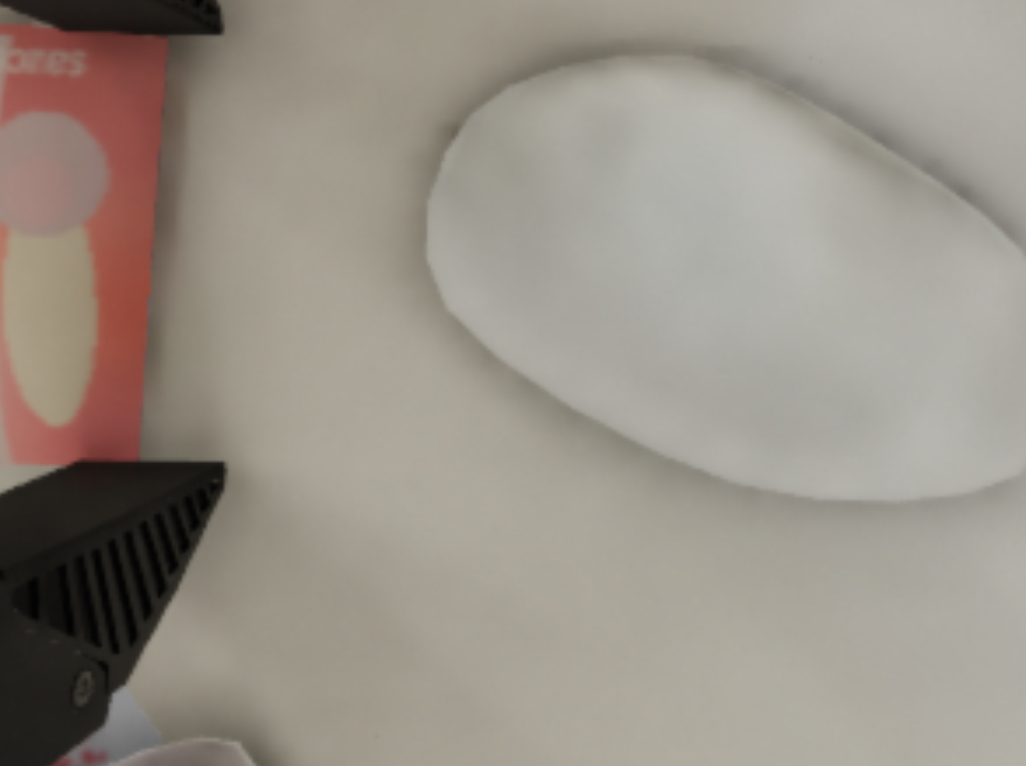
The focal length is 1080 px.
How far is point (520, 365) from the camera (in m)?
0.183
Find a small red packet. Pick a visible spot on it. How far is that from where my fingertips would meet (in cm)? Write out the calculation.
Where the fingertips would meet: pixel (174, 249), depth ≈ 20.4 cm
Small red packet: pixel (85, 127), depth ≈ 18.7 cm
Forward = object depth - fingertip depth = 18.7 - 20.4 = -1.7 cm
Right of the fingertips ≈ -0.9 cm
Down from the fingertips ≈ -2.1 cm
Total distance = √(forward² + right² + down²) = √((-1.7)² + (-0.9)² + (-2.1)²) = 2.8 cm
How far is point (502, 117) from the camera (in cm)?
18.0
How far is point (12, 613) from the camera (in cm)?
13.2
